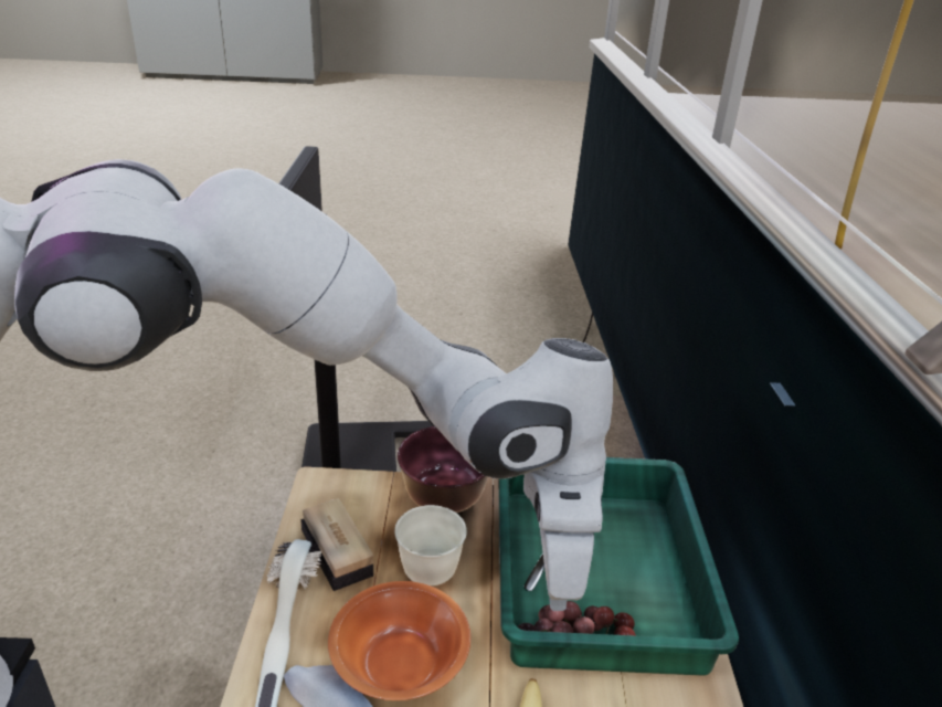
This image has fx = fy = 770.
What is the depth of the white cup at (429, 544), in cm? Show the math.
True size ≈ 8.8 cm
Opposite edges: (395, 534), (460, 553)
Apparent size = √((460 - 395)² + (553 - 534)²) = 68 px
Distance = focal length × true size / apparent size = 770 × 8.8 / 68 = 99.6 cm
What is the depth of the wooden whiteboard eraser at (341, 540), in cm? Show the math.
True size ≈ 5.7 cm
Opposite edges: (321, 551), (359, 531)
Apparent size = √((359 - 321)² + (551 - 531)²) = 43 px
Distance = focal length × true size / apparent size = 770 × 5.7 / 43 = 102.1 cm
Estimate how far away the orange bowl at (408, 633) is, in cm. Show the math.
True size ≈ 16.3 cm
Opposite edges: (327, 640), (470, 640)
Apparent size = 470 - 327 = 143 px
Distance = focal length × true size / apparent size = 770 × 16.3 / 143 = 87.8 cm
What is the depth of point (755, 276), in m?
1.363
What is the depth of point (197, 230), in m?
0.574
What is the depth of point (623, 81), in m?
2.263
